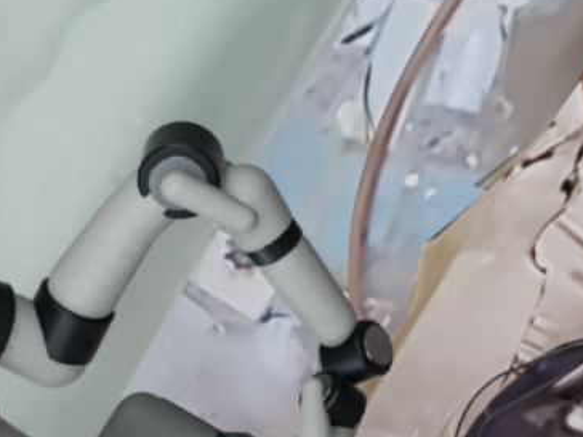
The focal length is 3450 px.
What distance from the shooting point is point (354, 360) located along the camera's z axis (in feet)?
12.120

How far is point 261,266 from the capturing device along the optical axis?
3.666 meters

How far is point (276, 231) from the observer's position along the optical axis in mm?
3640

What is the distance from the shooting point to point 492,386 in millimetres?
3916

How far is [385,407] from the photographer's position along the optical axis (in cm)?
396.1

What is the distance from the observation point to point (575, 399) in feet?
12.615

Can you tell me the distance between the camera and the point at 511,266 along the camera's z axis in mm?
3970

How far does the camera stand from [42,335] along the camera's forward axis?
369.8cm

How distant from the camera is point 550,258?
12.964 ft
